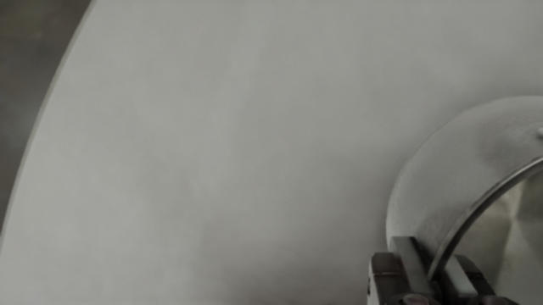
Which of the spot at pixel <404, 267> or the spot at pixel <428, 167> is the shorter distance from the camera?
spot at pixel <404, 267>
Distance from camera: which is greater, the spot at pixel <462, 163> or the spot at pixel <28, 130>?
spot at pixel <28, 130>
How much farther off is the spot at pixel <24, 74> than the spot at pixel <509, 154>, in m?
0.862
does the spot at pixel <29, 16> sit further than 0.54 metres away from the lens
yes
